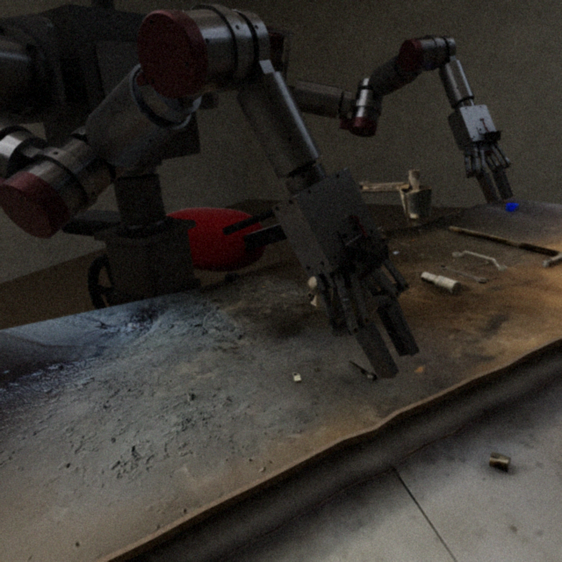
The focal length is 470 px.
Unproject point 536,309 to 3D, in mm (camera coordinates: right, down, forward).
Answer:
(394, 44, 719)

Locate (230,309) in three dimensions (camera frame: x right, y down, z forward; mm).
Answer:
(-88, 50, 816)

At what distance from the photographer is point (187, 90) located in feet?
1.256

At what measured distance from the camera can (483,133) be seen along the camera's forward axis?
100.2cm

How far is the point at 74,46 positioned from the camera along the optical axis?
2.642 ft

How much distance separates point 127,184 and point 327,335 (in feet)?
1.867

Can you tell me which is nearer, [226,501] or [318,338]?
[226,501]

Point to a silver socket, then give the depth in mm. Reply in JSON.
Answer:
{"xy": [449, 287], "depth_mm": 793}

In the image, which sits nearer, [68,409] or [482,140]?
[68,409]

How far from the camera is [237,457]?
0.468 metres

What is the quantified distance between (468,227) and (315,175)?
84.2cm

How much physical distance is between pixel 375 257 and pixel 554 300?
463 mm

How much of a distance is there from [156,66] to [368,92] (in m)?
0.966

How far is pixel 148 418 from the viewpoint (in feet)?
1.772

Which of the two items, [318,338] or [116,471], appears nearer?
[116,471]

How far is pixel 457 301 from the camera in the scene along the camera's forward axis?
769 mm

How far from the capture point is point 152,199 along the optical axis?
1.019 m

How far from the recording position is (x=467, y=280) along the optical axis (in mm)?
850
